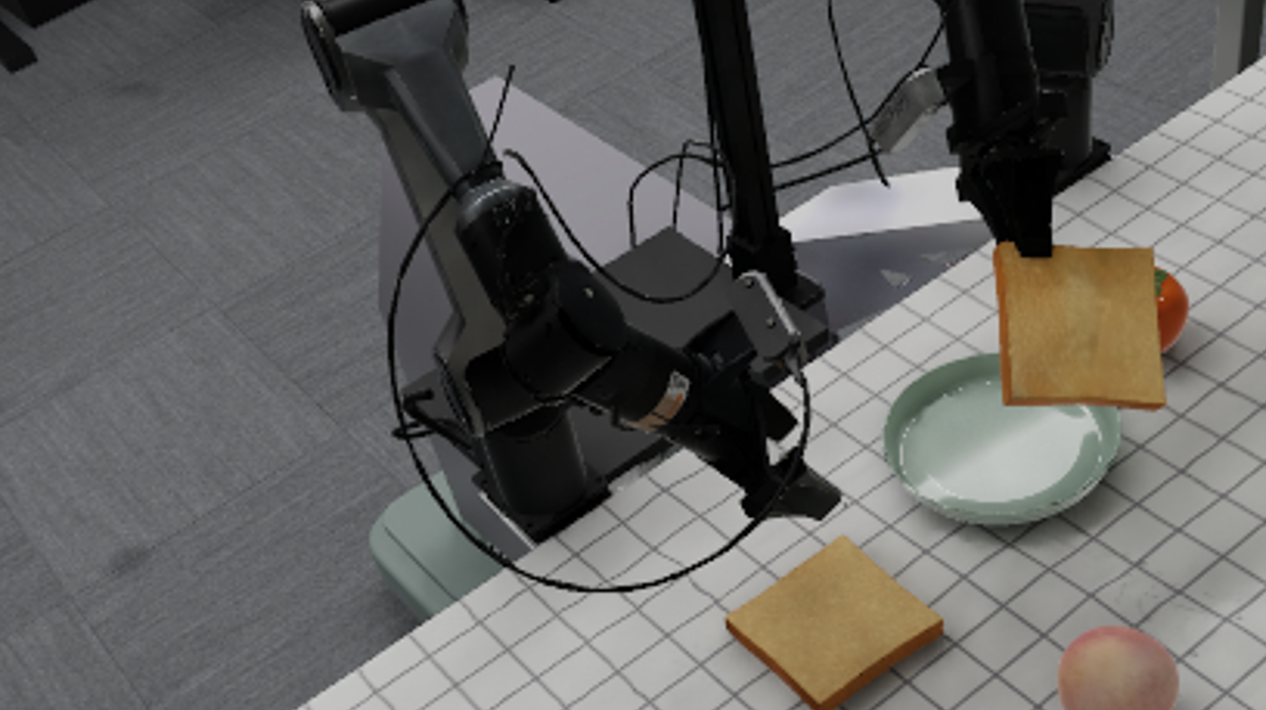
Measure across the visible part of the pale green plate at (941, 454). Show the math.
Physical span ≈ 17.6 cm
Edges: (894, 400), (1091, 488)
Span in pixels = sqrt((1091 - 894)^2 + (488 - 400)^2) = 216 px
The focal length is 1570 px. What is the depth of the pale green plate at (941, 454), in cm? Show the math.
Distance from the camera = focal length * physical span / span in pixels = 1570 * 17.6 / 216 = 127.9 cm
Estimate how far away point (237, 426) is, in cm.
263.8
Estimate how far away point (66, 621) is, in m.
2.39
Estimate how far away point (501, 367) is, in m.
1.18
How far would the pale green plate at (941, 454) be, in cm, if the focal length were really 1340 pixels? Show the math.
Distance from the camera = focal length * physical span / span in pixels = 1340 * 17.6 / 216 = 109.2 cm
